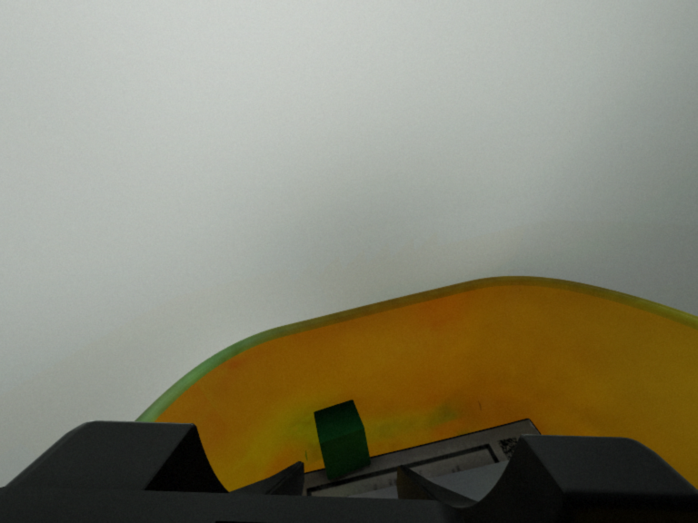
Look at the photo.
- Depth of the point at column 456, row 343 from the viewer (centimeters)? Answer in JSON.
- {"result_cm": 20.9}
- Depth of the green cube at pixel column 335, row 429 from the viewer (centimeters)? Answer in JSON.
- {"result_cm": 18.8}
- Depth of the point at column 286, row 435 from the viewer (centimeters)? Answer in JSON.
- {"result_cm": 21.1}
